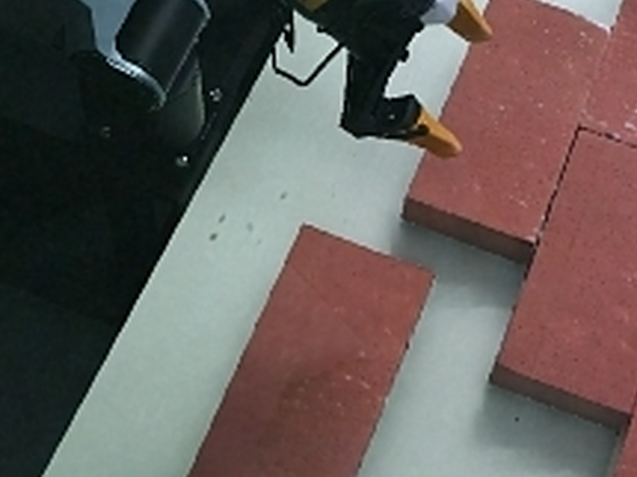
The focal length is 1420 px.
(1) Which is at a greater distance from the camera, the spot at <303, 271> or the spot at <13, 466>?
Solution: spot at <13, 466>
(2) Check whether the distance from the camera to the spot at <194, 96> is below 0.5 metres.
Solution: No.
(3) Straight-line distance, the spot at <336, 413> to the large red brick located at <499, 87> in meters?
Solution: 0.33
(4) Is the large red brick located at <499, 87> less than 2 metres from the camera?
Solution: Yes.
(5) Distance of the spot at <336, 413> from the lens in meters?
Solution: 1.14
